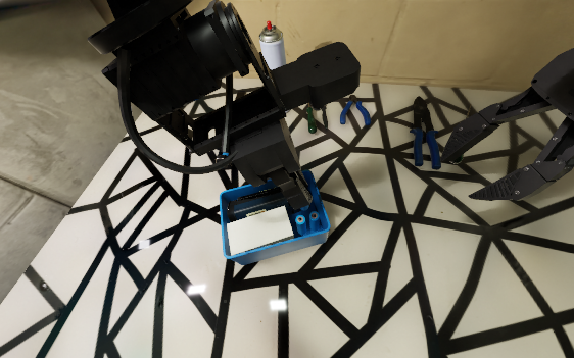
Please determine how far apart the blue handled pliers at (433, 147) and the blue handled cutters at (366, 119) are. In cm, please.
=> 17.5
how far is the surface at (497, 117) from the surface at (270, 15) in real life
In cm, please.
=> 59.2
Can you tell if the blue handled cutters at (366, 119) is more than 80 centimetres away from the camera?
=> No
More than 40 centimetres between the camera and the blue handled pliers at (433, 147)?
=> Yes
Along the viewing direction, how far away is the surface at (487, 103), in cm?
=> 57.8
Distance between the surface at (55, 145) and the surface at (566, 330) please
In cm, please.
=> 113.2
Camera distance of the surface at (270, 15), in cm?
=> 59.4
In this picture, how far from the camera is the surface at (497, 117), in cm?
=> 25.6
